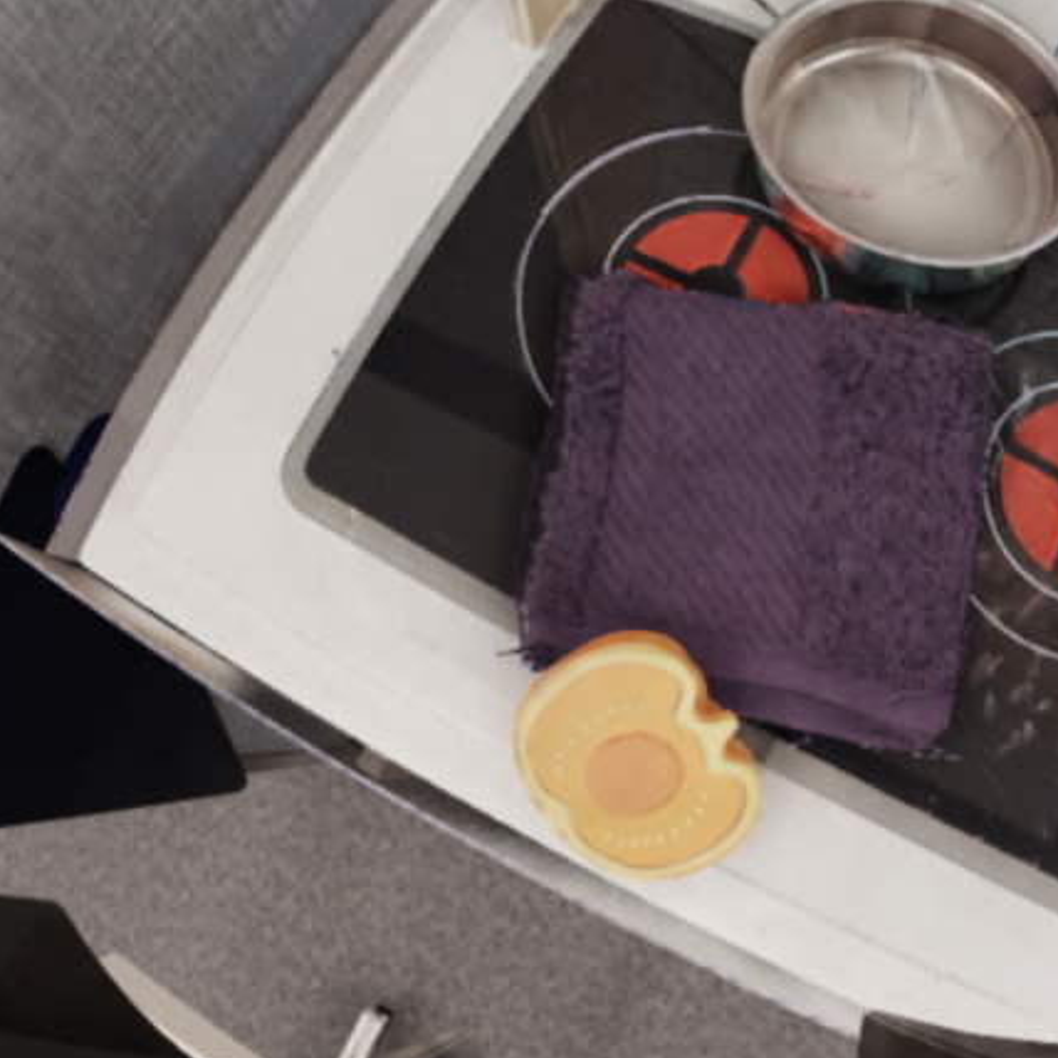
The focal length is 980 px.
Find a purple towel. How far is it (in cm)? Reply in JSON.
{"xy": [804, 512], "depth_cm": 23.4}
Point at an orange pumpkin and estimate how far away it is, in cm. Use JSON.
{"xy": [661, 752], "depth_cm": 21.1}
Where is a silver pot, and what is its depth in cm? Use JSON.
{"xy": [940, 87], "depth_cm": 26.0}
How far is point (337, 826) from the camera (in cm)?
87.4
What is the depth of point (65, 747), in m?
0.41
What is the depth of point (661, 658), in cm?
20.2
